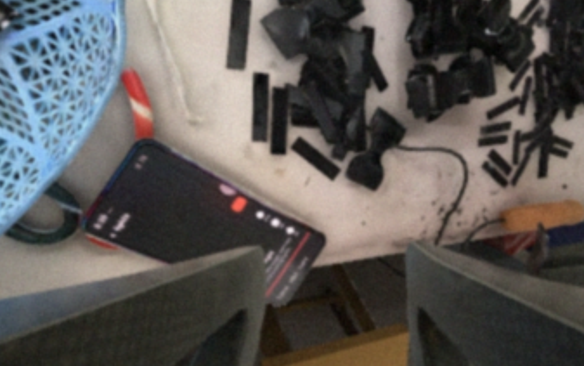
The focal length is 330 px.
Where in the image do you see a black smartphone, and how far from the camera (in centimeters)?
[189, 209], 24.1 centimeters

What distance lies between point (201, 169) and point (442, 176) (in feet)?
0.716

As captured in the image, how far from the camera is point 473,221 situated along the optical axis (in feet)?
1.067

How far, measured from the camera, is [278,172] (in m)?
0.266

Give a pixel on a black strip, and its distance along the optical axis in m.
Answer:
(324, 122), 0.253 m

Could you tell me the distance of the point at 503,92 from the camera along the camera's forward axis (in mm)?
297

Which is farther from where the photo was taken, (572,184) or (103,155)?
(572,184)

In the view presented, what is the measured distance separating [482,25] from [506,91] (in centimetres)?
9.0

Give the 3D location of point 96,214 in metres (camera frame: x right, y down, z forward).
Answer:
(-0.116, 0.019, 0.227)

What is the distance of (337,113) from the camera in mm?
255

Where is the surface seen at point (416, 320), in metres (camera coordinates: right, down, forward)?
(0.024, 0.026, 0.058)

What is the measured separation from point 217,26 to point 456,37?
0.571ft

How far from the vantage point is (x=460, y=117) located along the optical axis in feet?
0.959

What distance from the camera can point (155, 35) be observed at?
228mm

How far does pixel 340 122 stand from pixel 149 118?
0.133 metres

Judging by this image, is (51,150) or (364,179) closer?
(51,150)

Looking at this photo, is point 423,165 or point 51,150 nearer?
point 51,150

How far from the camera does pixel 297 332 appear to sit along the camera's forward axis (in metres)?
1.130

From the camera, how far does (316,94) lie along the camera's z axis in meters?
0.246
